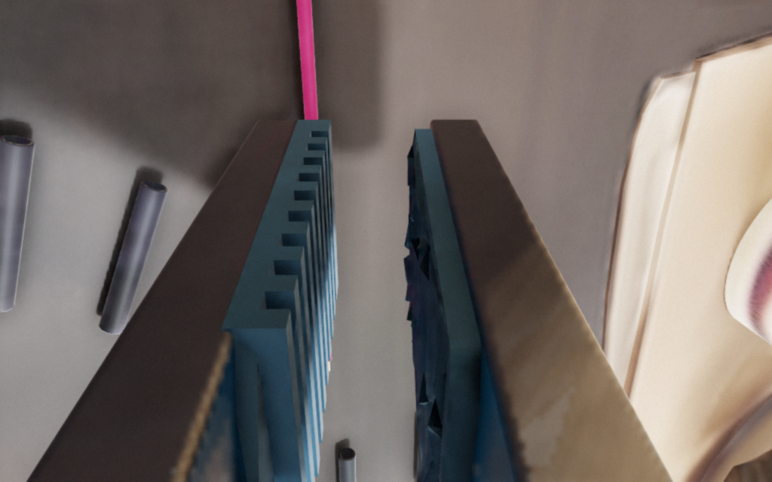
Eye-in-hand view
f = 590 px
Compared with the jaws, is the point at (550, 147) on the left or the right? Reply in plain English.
Should be right.
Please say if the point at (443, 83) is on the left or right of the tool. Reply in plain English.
Right.
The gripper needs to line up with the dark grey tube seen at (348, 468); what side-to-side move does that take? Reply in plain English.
It's 0.2 in to the left.
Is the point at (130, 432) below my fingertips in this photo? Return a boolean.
True.
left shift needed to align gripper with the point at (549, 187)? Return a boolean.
False
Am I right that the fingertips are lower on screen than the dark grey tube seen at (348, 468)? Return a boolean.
False.
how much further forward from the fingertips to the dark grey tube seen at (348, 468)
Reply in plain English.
Around 0.6 in forward.
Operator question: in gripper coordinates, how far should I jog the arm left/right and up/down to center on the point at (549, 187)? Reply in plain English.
The sideways and vertical offset from the gripper's axis to the point at (549, 187) is 1.5 in to the right and 0.7 in down.
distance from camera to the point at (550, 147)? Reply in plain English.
The camera is 4.7 in from the point at (550, 147).
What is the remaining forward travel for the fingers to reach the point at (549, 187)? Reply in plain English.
About 1.8 in along the axis.
